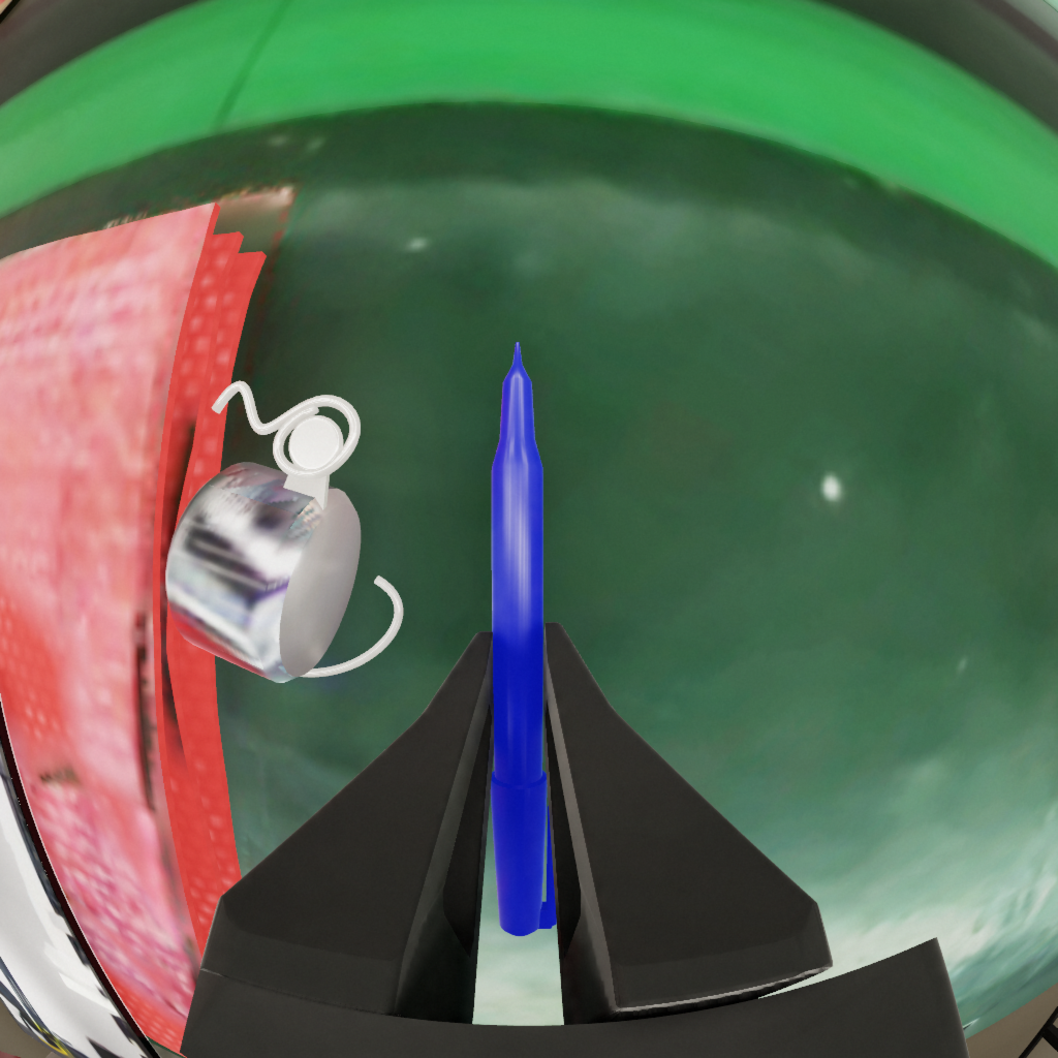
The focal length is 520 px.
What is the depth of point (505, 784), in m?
0.10
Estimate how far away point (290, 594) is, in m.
0.09
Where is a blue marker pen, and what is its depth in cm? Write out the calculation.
Position in the image: (525, 746)
Edges: (493, 639), (543, 638)
Size in pixels = √((543 - 493)² + (639 - 638)²) = 50 px
Real size ≈ 1.0 cm
Depth = focal length · real size / size in pixels = 520 · 1.0 / 50 = 10.4 cm
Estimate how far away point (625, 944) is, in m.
0.03
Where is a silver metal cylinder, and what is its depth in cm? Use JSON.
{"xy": [239, 582], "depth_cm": 8.2}
